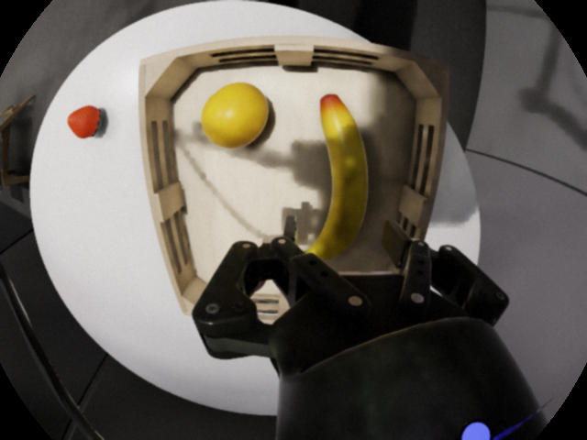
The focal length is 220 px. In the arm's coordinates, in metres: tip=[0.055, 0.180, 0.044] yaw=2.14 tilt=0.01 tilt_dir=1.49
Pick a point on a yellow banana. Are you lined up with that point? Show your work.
Yellow banana: pixel (342, 209)
Where the gripper would land: (328, 195)
Error right in the image ≈ 0.009 m
Error up in the image ≈ -0.002 m
Image right, in the arm's axes = (cos(yaw), sin(yaw)) = (cos(2.14), sin(2.14)) = (-0.539, 0.842)
Image up, in the arm's axes = (-sin(yaw), cos(yaw)) = (-0.842, -0.539)
Move = error right · image right + error up · image up = 0.009 · (-0.539, 0.842) + (-0.002) · (-0.842, -0.539) = (-0.003, 0.009) m
Target = tip + move = (0.055, 0.180) + (-0.003, 0.009) = (0.052, 0.189) m
Length of the move = √((-0.003)² + 0.009²) = 0.009 m
Lined up (within 0.02 m)? 0.009 < 0.02, so yes
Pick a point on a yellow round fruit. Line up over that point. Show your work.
Yellow round fruit: pixel (228, 126)
Where the gripper would land: (328, 195)
Error right in the image ≈ -0.089 m
Error up in the image ≈ 0.072 m
Image right, in the arm's axes = (cos(yaw), sin(yaw)) = (cos(2.14), sin(2.14)) = (-0.539, 0.842)
Image up, in the arm's axes = (-sin(yaw), cos(yaw)) = (-0.842, -0.539)
Move = error right · image right + error up · image up = -0.089 · (-0.539, 0.842) + 0.072 · (-0.842, -0.539) = (-0.013, -0.114) m
Target = tip + move = (0.055, 0.180) + (-0.013, -0.114) = (0.042, 0.066) m
Length of the move = √((-0.013)² + (-0.114)²) = 0.115 m
Lined up to begin with (within 0.02 m)? 0.115 ≥ 0.02, so no
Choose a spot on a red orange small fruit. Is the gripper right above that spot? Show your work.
Red orange small fruit: pixel (84, 121)
Where the gripper would land: (328, 195)
Error right in the image ≈ -0.290 m
Error up in the image ≈ 0.104 m
Image right, in the arm's axes = (cos(yaw), sin(yaw)) = (cos(2.14), sin(2.14)) = (-0.539, 0.842)
Image up, in the arm's axes = (-sin(yaw), cos(yaw)) = (-0.842, -0.539)
Move = error right · image right + error up · image up = -0.290 · (-0.539, 0.842) + 0.104 · (-0.842, -0.539) = (0.069, -0.300) m
Target = tip + move = (0.055, 0.180) + (0.069, -0.300) = (0.124, -0.120) m
Length of the move = √(0.069² + (-0.300)²) = 0.308 m
Lined up (within 0.02 m)? 0.308 ≥ 0.02, so no
